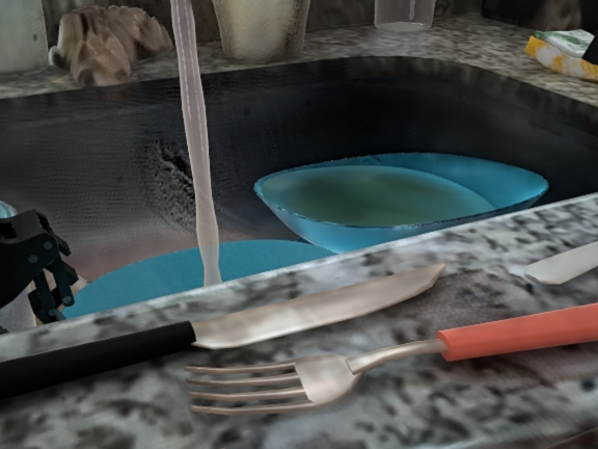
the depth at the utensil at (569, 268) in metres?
0.270m.
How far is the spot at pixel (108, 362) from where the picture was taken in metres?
0.210m.
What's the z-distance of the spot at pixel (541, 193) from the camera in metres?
0.479m.
